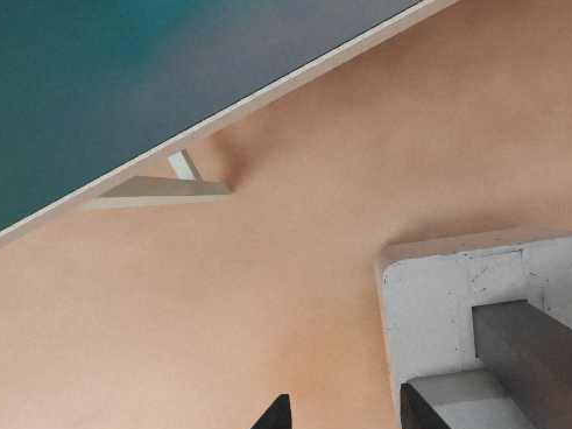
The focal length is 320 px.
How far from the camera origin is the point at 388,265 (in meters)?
0.649

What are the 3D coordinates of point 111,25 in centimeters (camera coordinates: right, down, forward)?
(-8.7, -9.8, 19.8)

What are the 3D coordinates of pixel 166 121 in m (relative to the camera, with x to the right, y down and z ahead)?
(-0.061, -0.049, 0.196)

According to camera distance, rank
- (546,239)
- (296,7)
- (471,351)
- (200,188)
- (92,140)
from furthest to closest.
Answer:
(200,188), (471,351), (546,239), (92,140), (296,7)

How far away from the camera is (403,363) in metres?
0.644

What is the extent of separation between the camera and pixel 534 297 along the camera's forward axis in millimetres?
580

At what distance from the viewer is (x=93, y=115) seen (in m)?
0.204

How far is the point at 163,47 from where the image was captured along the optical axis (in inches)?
7.60

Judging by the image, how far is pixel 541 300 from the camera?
577mm

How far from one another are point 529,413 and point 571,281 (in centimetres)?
32.7

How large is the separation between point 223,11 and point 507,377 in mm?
642

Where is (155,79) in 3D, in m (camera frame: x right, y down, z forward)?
(-0.065, -0.071, 0.195)

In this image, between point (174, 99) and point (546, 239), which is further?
point (546, 239)

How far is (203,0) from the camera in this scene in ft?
0.614

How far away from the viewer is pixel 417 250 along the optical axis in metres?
0.700

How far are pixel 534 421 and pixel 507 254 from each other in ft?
1.038

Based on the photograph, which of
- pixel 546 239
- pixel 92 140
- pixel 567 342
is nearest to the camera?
pixel 92 140

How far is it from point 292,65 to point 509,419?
67.4 centimetres

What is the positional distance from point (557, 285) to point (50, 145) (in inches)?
32.24

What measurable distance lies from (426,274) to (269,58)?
583 millimetres

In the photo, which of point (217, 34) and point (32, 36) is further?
point (32, 36)

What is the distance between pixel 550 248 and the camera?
22.33 inches
